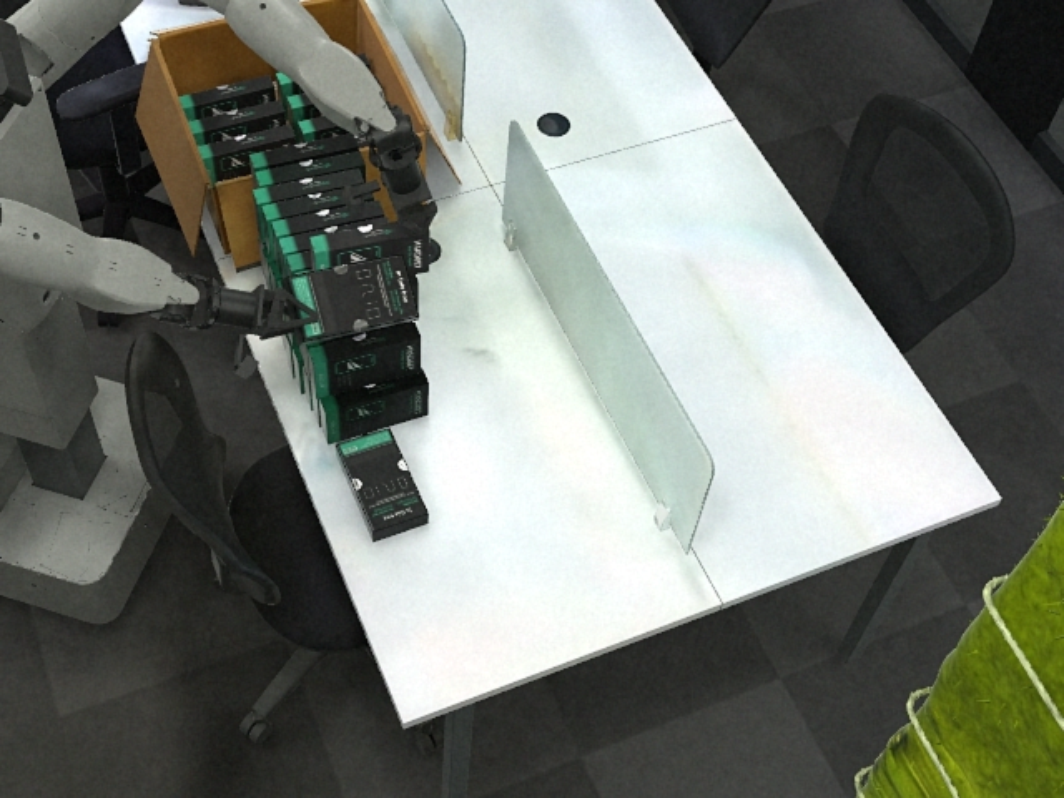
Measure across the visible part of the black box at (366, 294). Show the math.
Physical size: about 17.1 cm
Edges: (309, 307), (410, 285)
Apparent size = sqrt((410 - 309)^2 + (307 - 285)^2) = 103 px
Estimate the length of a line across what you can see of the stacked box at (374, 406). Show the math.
Physical size: about 20.6 cm
Edges: (321, 422), (428, 390)
Apparent size = sqrt((428 - 321)^2 + (422 - 390)^2) = 112 px
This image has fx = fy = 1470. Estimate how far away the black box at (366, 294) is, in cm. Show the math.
Depth = focal length * physical size / apparent size = 1470 * 17.1 / 103 = 244.0 cm
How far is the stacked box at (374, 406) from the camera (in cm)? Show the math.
Depth = focal length * physical size / apparent size = 1470 * 20.6 / 112 = 270.4 cm
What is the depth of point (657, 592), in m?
2.62
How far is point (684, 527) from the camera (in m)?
2.61
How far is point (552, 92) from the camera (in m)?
3.33
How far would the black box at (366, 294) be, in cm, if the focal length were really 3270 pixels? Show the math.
Depth = focal length * physical size / apparent size = 3270 * 17.1 / 103 = 542.9 cm
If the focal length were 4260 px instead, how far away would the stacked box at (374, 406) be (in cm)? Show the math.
Depth = focal length * physical size / apparent size = 4260 * 20.6 / 112 = 783.5 cm
